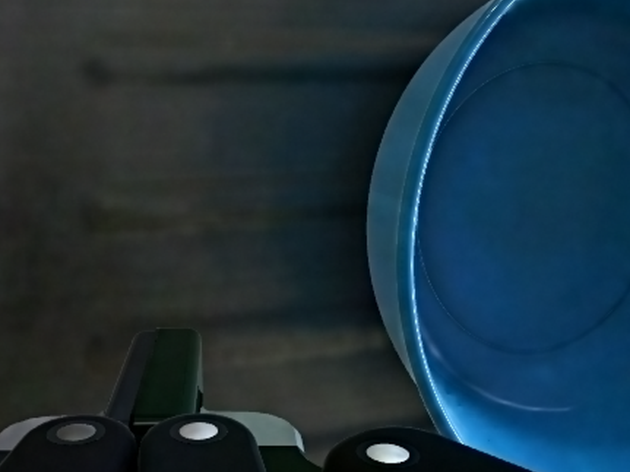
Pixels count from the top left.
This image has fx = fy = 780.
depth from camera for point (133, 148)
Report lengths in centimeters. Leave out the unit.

14.7

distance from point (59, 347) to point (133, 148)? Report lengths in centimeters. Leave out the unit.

4.1

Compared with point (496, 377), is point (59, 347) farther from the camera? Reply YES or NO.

NO.

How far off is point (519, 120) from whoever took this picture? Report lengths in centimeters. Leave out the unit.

17.6

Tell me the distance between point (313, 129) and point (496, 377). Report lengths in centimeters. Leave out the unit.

7.0

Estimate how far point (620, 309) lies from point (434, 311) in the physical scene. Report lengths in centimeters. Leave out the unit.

5.2

